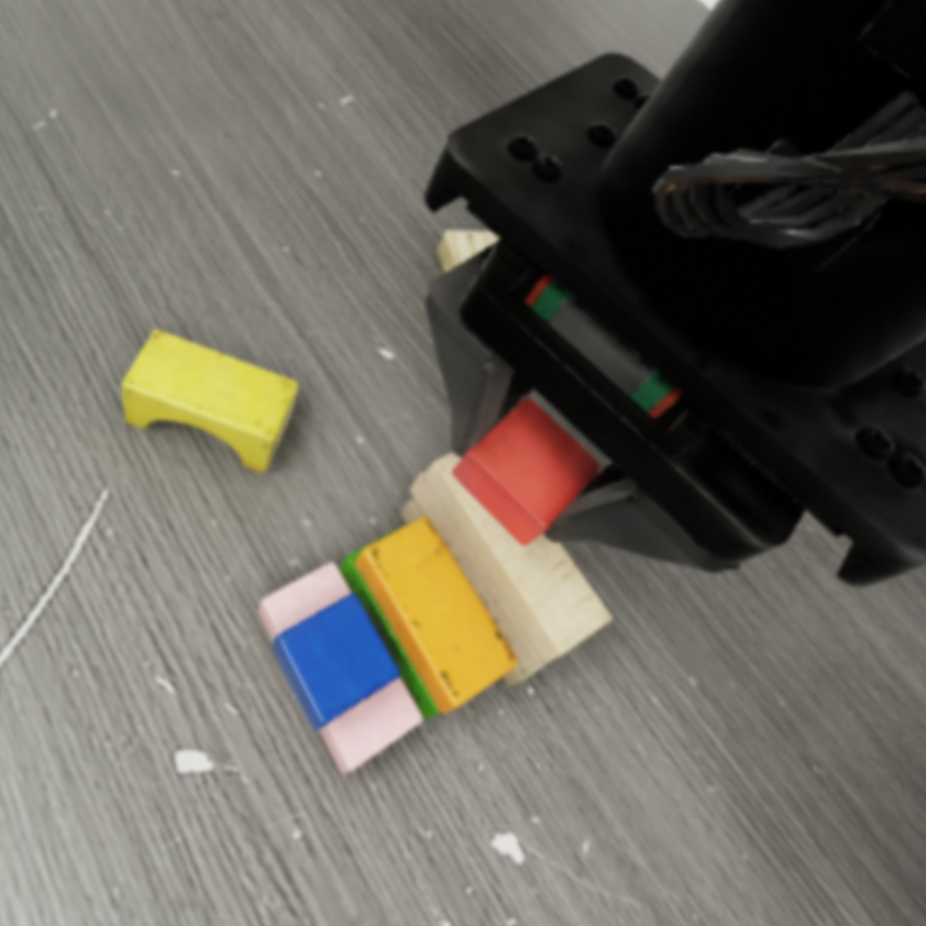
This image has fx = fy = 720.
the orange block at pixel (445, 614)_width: 3 centimeters
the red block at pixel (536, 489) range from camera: 20 centimeters
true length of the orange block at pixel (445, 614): 6 centimeters
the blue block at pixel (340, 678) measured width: 3 centimeters
